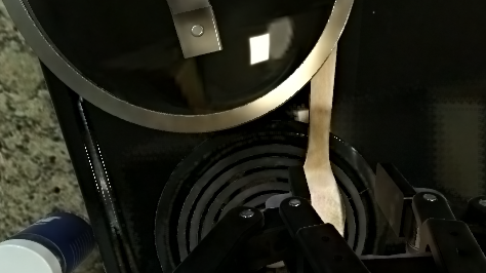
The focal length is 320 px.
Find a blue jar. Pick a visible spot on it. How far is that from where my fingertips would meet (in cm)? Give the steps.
Where the fingertips would meet: pixel (338, 179), depth ≈ 16.8 cm
Blue jar: pixel (78, 244), depth ≈ 32.8 cm
Ahead = object depth - fingertip depth = 32.8 - 16.8 = 16.0 cm
Right of the fingertips ≈ -24.5 cm
Down from the fingertips ≈ 7.4 cm
Straight-line distance = sqrt(ahead^2 + right^2 + down^2) = sqrt(16.0^2 + (-24.5)^2 + 7.4^2) = 30.2 cm
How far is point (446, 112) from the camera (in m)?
0.311
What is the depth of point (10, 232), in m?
0.354
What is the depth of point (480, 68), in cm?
30.4
